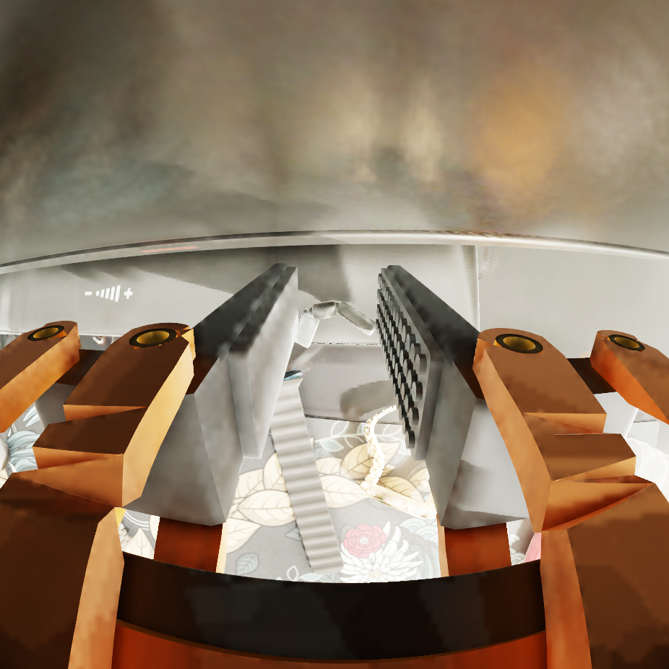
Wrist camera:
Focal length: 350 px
Q: distance from the spot at (308, 152) to the ribbed watch strap at (300, 463)?
A: 17.5 centimeters
Q: Distance from camera to the ribbed watch strap at (300, 463): does it exceed 14 centimeters? (Y/N)
A: Y
Q: Tell me the distance between the camera and the gold wristwatch at (425, 510).
A: 16.5 centimeters
Q: The spot at (308, 152) or the spot at (333, 532), farther from camera?
A: the spot at (333, 532)
Q: Identify the one closer to the camera: the spot at (297, 219) or the spot at (134, 481).
A: the spot at (134, 481)
Q: Depth ordering question: the spot at (105, 297) in front of the spot at (596, 420) relative to the camera? (Y/N)
A: N
